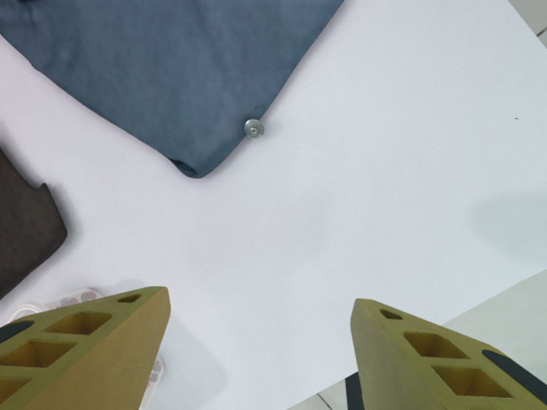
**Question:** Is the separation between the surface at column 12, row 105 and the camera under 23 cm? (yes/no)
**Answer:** no

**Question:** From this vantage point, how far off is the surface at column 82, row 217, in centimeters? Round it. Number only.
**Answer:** 32

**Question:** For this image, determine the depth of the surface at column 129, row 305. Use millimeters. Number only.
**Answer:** 75

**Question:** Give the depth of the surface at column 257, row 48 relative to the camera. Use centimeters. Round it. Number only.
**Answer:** 23

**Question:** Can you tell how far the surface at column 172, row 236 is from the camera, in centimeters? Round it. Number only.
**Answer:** 30

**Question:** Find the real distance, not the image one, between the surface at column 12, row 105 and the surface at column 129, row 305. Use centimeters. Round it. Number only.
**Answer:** 38

